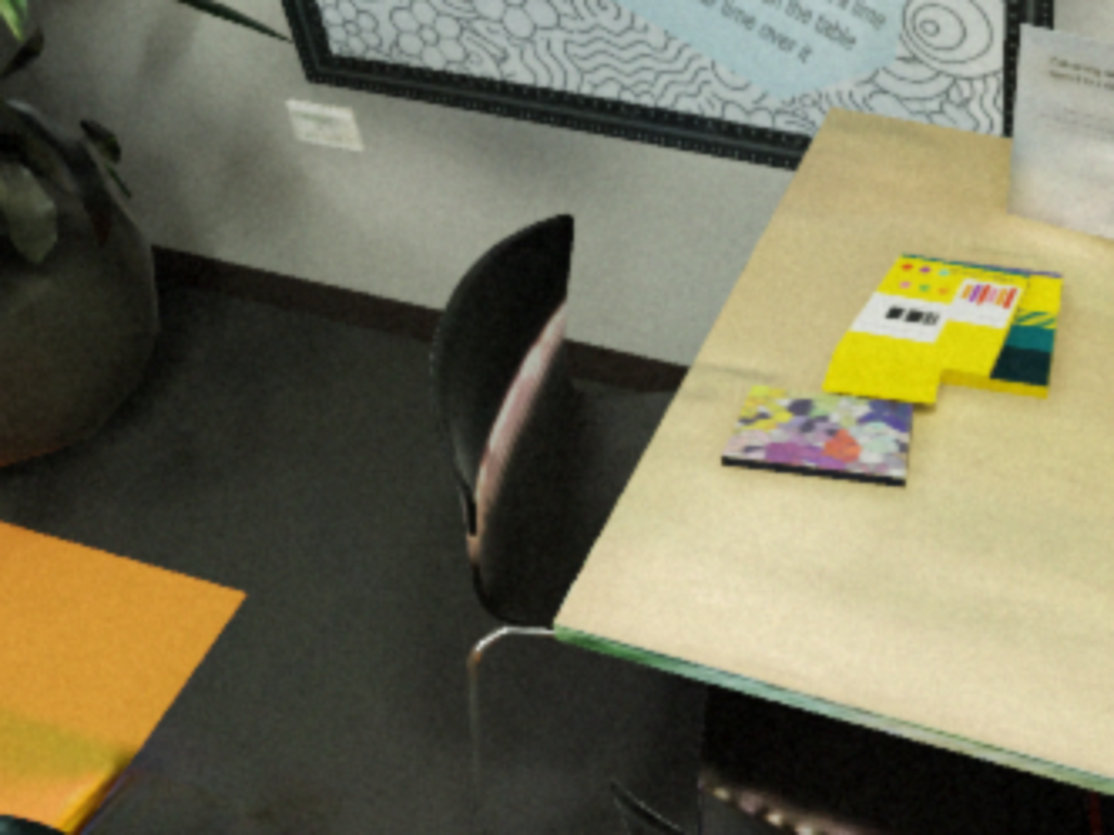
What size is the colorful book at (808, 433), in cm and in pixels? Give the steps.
Actual size ~ 19.9 cm
Edges: (735, 425), (908, 446)
Size in pixels = sqrt((908 - 735)**2 + (446 - 425)**2) = 174 px
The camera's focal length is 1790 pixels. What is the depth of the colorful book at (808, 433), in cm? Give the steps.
Depth = focal length * actual size / size in pixels = 1790 * 19.9 / 174 = 204.7 cm
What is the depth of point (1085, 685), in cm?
180.1
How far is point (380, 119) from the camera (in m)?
2.89
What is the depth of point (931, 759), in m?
2.10
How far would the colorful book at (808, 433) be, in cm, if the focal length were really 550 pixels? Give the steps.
Depth = focal length * actual size / size in pixels = 550 * 19.9 / 174 = 62.9 cm
